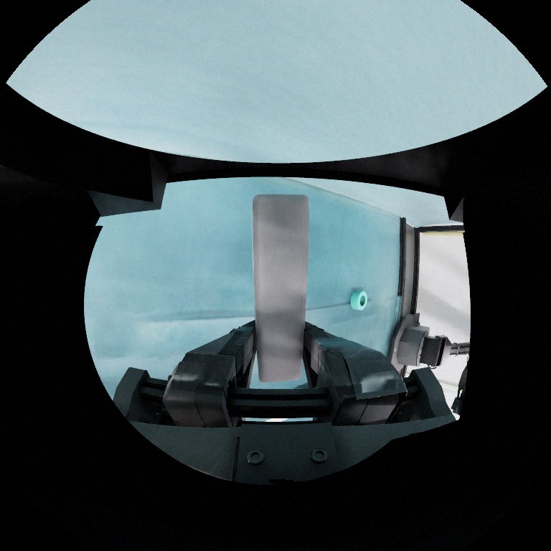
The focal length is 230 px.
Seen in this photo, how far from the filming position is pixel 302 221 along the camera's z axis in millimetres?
123

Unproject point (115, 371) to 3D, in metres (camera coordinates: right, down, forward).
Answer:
(-0.192, 0.115, 0.210)

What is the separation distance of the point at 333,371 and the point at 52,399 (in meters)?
0.093

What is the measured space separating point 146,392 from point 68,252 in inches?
3.84

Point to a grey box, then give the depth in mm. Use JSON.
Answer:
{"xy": [278, 233], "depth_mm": 123}

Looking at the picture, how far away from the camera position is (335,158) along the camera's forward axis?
1.013ft

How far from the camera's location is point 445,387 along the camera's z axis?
2.528ft

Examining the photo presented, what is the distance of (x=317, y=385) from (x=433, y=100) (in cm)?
26.6

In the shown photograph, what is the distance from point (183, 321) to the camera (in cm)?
26.7

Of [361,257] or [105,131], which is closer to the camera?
[105,131]

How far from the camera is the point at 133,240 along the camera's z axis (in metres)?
0.224

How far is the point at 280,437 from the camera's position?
51mm

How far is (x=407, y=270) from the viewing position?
0.725 m

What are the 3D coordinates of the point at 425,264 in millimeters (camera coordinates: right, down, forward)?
(715, -53, 931)

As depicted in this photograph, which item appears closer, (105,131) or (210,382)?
(210,382)

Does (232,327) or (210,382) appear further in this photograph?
(232,327)

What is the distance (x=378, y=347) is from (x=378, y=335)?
0.141 feet

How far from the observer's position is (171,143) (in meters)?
0.216
